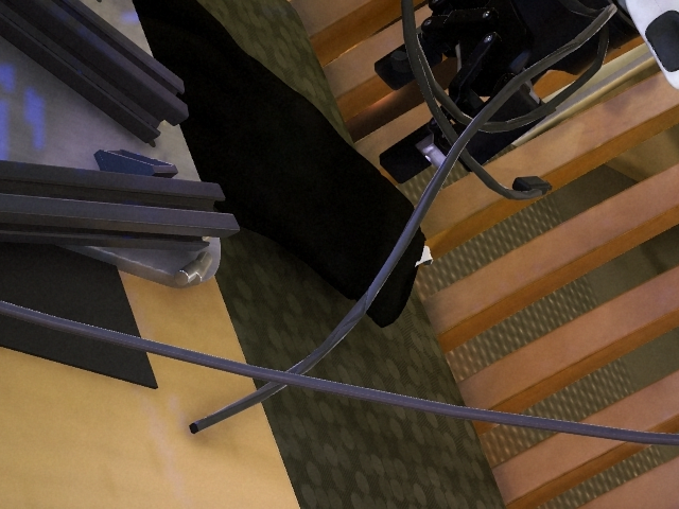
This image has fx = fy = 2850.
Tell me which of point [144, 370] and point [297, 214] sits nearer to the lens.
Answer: That would be point [144, 370].
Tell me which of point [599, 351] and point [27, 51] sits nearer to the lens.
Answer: That would be point [27, 51].
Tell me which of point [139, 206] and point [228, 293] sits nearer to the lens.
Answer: That would be point [139, 206].
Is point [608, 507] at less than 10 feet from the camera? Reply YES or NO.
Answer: YES
